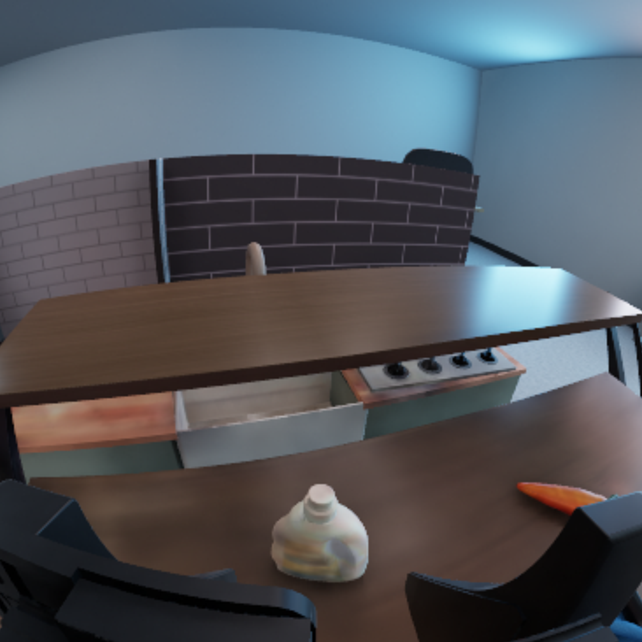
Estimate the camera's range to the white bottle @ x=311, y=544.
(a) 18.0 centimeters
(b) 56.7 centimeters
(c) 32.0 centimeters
a
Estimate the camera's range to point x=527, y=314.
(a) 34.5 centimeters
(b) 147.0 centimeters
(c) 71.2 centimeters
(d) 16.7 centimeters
a
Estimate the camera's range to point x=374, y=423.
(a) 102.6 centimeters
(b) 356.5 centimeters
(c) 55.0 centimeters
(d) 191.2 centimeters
c
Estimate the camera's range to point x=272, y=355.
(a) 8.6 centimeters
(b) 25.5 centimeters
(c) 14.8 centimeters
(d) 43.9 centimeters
b
